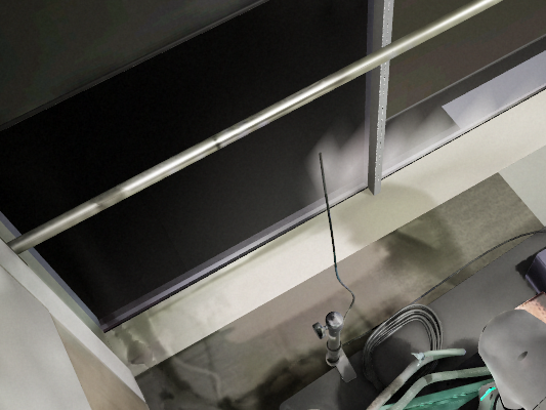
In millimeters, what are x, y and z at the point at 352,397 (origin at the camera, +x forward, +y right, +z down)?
(1444, 158, 379)

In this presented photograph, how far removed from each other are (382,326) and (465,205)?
1.29m

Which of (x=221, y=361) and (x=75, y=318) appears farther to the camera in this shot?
(x=221, y=361)

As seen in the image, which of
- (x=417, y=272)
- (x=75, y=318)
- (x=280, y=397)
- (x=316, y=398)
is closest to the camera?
(x=316, y=398)

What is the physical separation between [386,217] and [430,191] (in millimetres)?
198

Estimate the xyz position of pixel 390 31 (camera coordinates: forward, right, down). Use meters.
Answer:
(1.946, 0.314, -0.462)

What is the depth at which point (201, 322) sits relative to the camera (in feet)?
8.34

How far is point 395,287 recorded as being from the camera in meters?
2.54

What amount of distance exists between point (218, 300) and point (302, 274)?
1.018ft

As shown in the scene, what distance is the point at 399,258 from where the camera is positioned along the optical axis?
2589 mm

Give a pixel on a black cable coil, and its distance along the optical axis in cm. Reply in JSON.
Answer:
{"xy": [374, 341], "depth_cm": 147.8}

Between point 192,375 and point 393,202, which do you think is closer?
point 192,375

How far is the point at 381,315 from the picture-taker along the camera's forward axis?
8.194 ft

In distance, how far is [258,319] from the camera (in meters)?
2.53

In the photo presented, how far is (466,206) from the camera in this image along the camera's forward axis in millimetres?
2661

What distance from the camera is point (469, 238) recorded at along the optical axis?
260.1 centimetres

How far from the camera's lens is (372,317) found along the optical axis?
249.7 centimetres

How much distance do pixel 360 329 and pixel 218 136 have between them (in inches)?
39.95
